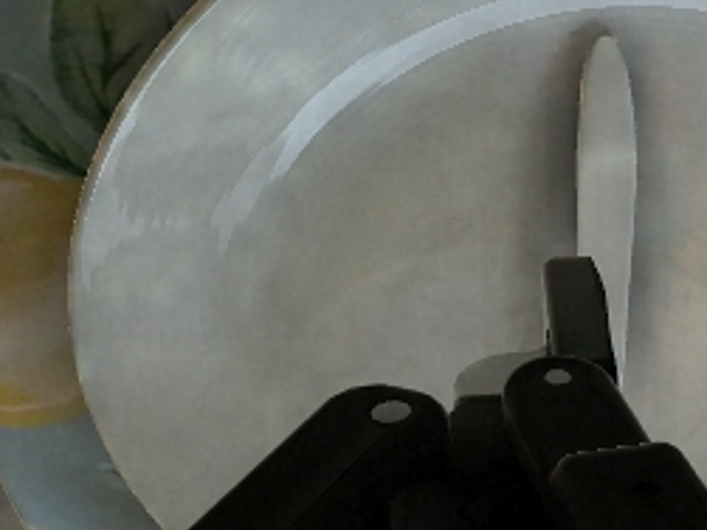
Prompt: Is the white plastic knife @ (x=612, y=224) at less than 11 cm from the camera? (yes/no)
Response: no

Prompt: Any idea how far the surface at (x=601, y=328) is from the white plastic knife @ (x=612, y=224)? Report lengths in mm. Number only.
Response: 87

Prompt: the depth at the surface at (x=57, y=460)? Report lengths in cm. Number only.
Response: 29.6

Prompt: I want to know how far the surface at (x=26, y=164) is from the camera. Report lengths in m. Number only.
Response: 0.245

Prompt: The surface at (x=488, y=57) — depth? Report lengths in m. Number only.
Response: 0.210

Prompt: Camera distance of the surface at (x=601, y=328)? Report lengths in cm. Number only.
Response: 13.9

